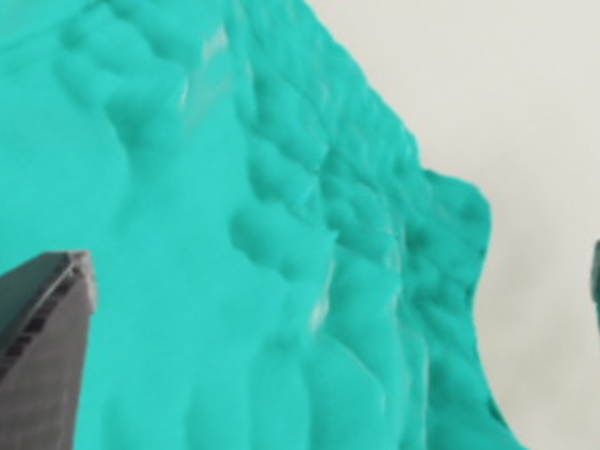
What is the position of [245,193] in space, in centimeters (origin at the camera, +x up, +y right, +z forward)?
(0.9, -1.5, 31.6)

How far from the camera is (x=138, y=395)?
0.266 metres

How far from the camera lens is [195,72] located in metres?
0.311

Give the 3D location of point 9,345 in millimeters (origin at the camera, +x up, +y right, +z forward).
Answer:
(-8, -19, 76)

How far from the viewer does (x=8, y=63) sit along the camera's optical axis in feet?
0.917

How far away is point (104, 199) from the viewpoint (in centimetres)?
27.8

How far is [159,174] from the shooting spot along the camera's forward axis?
0.293 meters

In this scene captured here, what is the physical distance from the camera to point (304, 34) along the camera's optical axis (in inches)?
14.08

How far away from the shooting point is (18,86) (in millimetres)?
276

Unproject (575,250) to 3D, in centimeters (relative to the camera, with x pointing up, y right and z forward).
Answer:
(-1.0, 11.0, 45.7)

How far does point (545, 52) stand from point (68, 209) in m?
0.305

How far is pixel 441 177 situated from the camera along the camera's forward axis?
14.77 inches

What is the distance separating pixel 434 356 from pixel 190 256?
9.2 centimetres

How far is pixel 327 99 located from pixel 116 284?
0.357 feet

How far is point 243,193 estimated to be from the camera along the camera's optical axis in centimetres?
31.6
